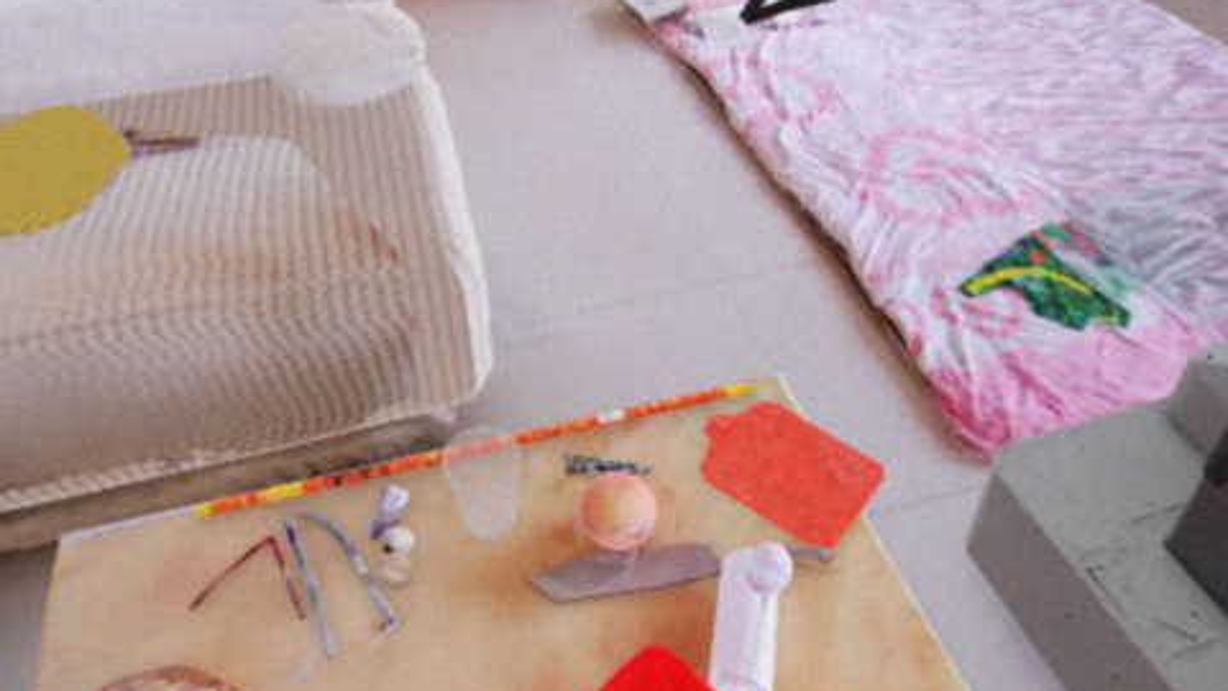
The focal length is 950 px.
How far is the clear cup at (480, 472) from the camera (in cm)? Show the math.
True size ≈ 11.0 cm
Edges: (480, 427), (480, 539)
Size in the image = 539 − 427 = 112 px
Distance from the camera = focal length × true size / size in the image = 950 × 11.0 / 112 = 93.3 cm
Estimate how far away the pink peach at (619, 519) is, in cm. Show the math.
True size ≈ 7.2 cm
Edges: (619, 471), (619, 549)
Size in the image = 549 − 471 = 78 px
Distance from the camera = focal length × true size / size in the image = 950 × 7.2 / 78 = 87.7 cm
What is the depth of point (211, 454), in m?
1.483
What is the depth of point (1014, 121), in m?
2.353
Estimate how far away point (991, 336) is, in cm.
177.0
